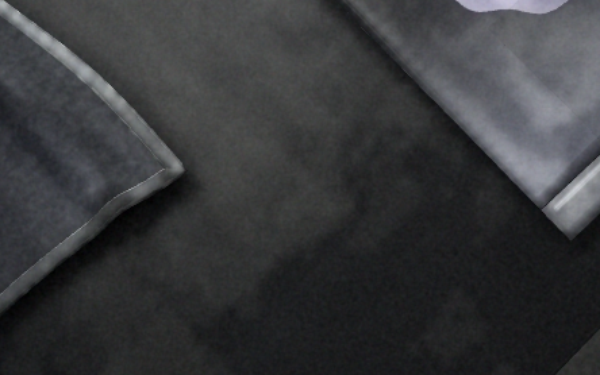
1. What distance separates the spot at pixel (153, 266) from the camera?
30.7cm
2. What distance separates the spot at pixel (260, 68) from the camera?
31.5cm
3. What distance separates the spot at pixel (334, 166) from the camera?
30.6cm
